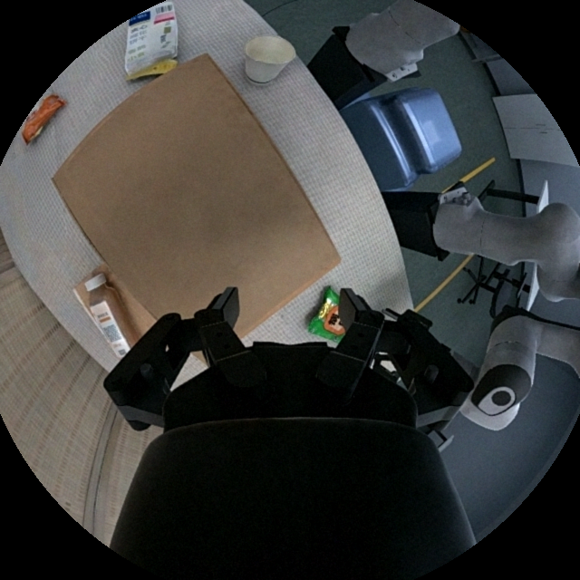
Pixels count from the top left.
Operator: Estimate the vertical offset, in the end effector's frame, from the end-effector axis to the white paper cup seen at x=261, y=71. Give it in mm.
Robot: up 295 mm
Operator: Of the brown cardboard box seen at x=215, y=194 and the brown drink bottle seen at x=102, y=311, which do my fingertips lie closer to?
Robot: the brown cardboard box
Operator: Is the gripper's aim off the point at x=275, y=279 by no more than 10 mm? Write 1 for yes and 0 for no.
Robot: 0
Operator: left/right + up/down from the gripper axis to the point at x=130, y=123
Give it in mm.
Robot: left 183 mm, then up 186 mm
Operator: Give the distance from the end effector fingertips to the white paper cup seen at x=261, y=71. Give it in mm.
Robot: 347 mm
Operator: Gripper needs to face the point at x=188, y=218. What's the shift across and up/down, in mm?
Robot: left 114 mm, then up 56 mm
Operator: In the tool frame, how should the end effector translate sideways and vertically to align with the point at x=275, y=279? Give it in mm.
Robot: left 17 mm, then down 29 mm
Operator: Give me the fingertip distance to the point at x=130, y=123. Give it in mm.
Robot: 271 mm
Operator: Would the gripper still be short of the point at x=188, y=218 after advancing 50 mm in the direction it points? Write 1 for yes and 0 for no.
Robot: 1
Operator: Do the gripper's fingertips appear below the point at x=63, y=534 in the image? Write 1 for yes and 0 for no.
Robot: 0
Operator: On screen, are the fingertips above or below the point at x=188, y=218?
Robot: below
